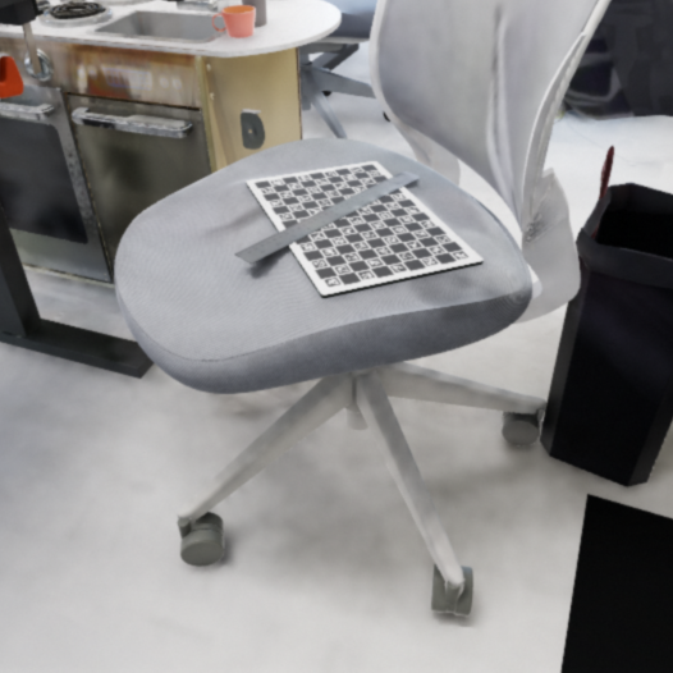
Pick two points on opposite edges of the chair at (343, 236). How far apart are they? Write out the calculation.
True span ≈ 57.2 cm
Endpoints: (158, 201), (580, 281)
Span in the image = √((580 − 158)² + (281 − 201)²) = 430 px
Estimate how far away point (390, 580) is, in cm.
96.0
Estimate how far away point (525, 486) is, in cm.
108.4
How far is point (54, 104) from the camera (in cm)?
128.6
